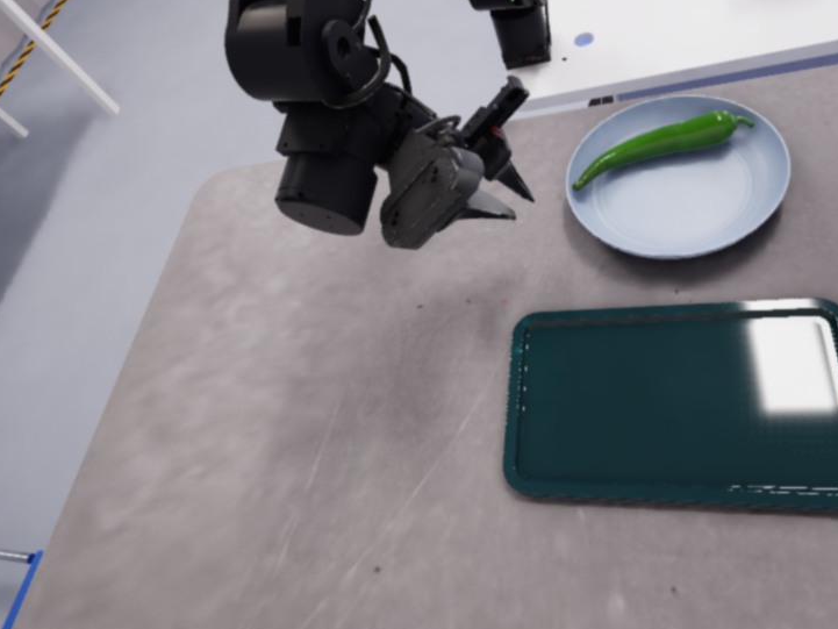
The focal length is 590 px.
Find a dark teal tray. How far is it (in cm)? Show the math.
Position in the image: (680, 438)
Endpoints: (695, 505), (705, 303)
Size in the image = √((705 − 695)² + (505 − 303)²) = 202 px
Real size ≈ 16.5 cm
Depth = focal length × real size ÷ size in the image = 590 × 16.5 ÷ 202 = 48.2 cm
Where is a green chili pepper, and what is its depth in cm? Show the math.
Position in the image: (724, 126)
Endpoints: (584, 171), (744, 117)
Size in the image = √((744 − 584)² + (171 − 117)²) = 169 px
Real size ≈ 15.5 cm
Depth = focal length × real size ÷ size in the image = 590 × 15.5 ÷ 169 = 54.1 cm
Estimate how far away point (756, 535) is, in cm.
40.7
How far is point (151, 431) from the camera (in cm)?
61.7
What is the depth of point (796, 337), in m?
0.464
